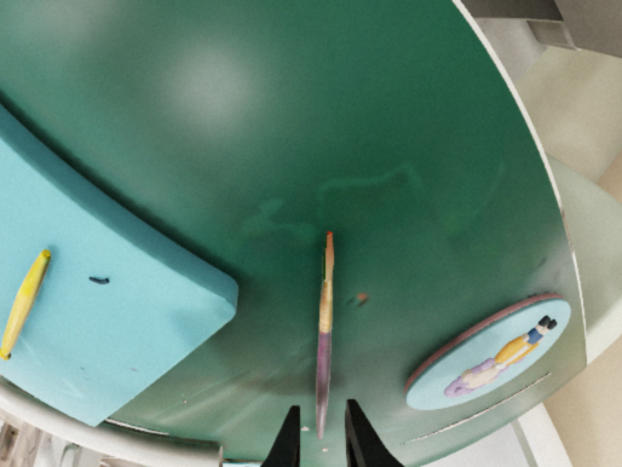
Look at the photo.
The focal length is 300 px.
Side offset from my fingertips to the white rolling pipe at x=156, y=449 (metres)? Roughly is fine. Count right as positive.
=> -0.11
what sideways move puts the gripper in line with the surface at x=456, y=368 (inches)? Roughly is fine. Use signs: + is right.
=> +2
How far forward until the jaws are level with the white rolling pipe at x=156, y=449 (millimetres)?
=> 13
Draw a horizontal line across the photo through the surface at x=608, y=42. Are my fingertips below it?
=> yes
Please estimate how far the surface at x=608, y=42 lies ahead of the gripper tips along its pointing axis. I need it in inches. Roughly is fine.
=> 5
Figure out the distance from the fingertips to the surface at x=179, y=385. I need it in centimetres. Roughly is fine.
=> 6
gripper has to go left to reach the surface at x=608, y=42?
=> no
